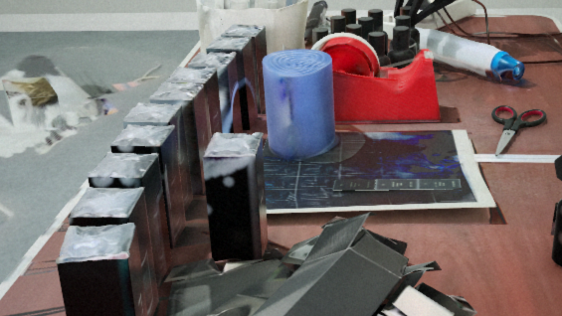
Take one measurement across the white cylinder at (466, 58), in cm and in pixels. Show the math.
Real size ≈ 4.1 cm
Endpoints: (463, 69), (472, 40)
Size in the image = √((472 - 463)² + (69 - 40)²) = 30 px
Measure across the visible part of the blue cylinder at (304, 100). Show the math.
Real size ≈ 7.9 cm
Endpoints: (265, 102), (334, 99)
Size in the image = √((334 - 265)² + (102 - 99)²) = 69 px
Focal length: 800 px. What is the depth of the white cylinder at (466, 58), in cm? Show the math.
Depth = focal length × real size / size in the image = 800 × 4.1 / 30 = 109.3 cm
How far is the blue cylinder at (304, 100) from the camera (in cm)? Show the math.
Depth = focal length × real size / size in the image = 800 × 7.9 / 69 = 91.6 cm
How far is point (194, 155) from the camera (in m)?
0.787
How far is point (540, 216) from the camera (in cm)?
74.1
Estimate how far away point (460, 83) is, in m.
1.076
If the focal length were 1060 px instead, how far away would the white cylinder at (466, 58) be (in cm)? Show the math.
Depth = focal length × real size / size in the image = 1060 × 4.1 / 30 = 144.9 cm
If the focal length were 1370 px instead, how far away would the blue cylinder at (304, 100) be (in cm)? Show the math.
Depth = focal length × real size / size in the image = 1370 × 7.9 / 69 = 156.9 cm
